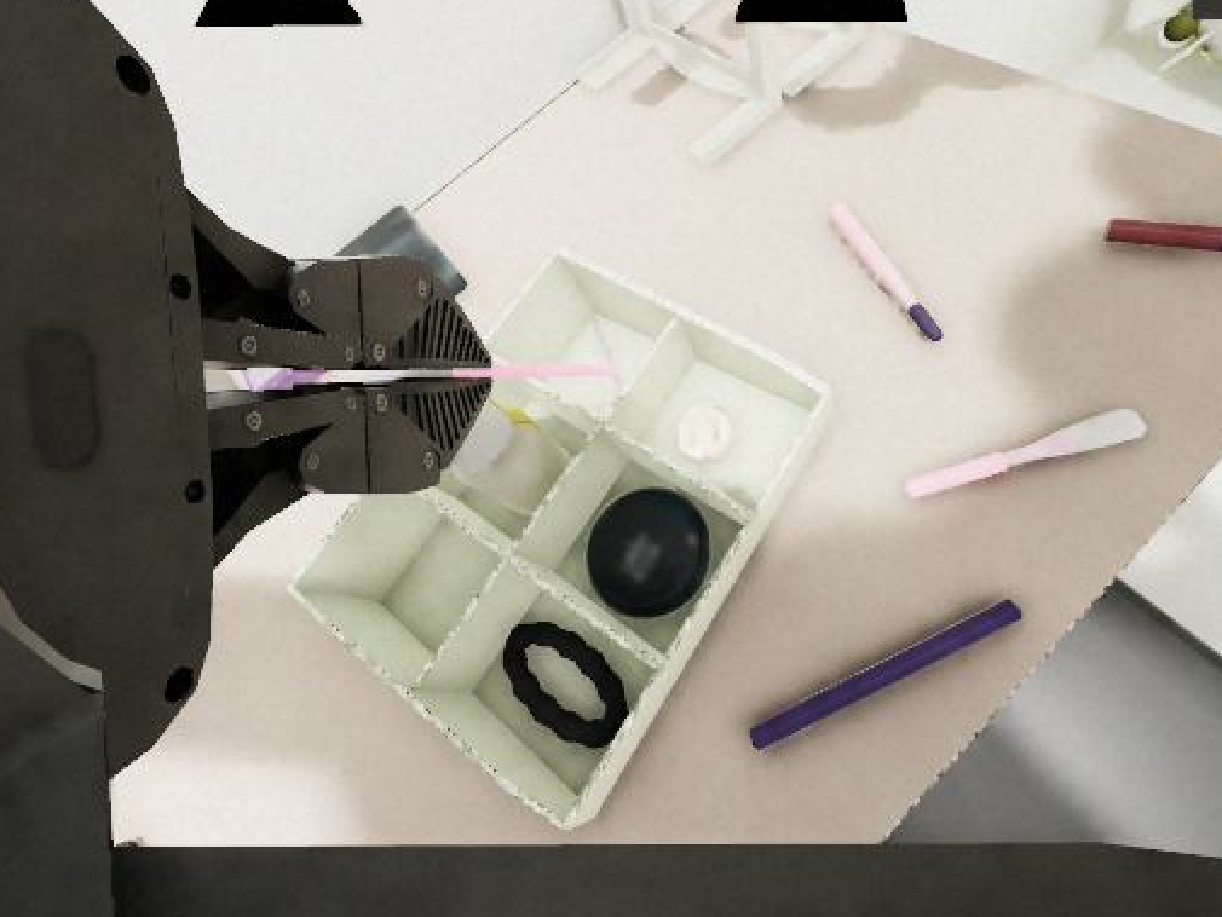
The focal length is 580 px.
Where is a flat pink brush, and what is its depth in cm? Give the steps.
Location: (1116, 424)
Endpoints: (905, 487), (1141, 419)
Size in the image = √((1141 - 905)² + (487 - 419)²) = 246 px
Physical size ≈ 11.0 cm
Depth = focal length · physical size / size in the image = 580 · 11.0 / 246 = 25.9 cm
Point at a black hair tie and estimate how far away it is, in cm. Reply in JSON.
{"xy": [611, 722], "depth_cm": 25.9}
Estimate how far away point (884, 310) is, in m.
0.328
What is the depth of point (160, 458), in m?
0.066
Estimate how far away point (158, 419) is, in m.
0.065
